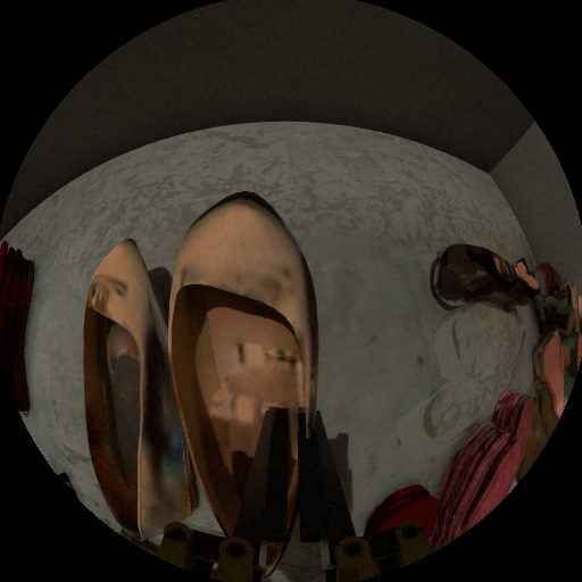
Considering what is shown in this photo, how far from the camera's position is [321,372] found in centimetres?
15.2

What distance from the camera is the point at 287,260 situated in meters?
0.09

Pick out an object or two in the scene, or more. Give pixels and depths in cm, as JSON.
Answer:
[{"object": "dark brown shoe", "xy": [479, 277], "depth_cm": 16.0}]

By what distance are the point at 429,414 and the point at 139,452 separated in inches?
9.53

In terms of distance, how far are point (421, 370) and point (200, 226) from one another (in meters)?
0.21

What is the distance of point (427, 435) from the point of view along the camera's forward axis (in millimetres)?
138

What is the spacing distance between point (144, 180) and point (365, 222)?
285mm

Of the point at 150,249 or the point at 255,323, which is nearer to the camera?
the point at 255,323

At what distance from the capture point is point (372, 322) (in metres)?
0.17

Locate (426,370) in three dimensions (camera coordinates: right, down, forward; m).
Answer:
(0.132, 0.077, 0.159)

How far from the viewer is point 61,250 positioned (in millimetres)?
155

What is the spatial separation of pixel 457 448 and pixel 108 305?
1.166 feet

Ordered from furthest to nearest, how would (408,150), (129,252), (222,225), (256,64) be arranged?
1. (408,150)
2. (256,64)
3. (129,252)
4. (222,225)

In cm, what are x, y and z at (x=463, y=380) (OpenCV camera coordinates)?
(19.4, 10.1, 15.8)

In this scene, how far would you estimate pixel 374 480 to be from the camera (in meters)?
0.12

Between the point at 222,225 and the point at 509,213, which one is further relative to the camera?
the point at 509,213

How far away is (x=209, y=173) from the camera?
0.673 ft

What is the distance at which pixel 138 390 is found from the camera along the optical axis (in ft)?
0.39
